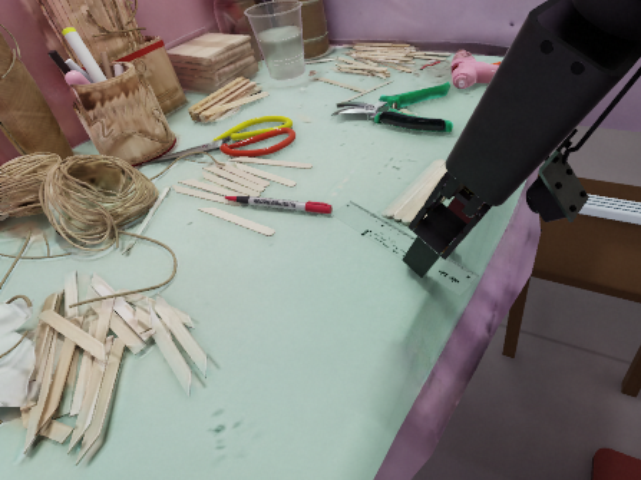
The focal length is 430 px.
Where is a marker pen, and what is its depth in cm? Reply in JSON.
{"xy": [241, 199], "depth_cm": 46.1}
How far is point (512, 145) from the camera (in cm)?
20.1
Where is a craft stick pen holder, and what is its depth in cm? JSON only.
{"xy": [135, 115], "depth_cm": 53.3}
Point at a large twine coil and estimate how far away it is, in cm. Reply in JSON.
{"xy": [99, 204], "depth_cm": 43.3}
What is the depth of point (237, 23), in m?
0.778
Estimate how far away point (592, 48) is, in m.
0.166
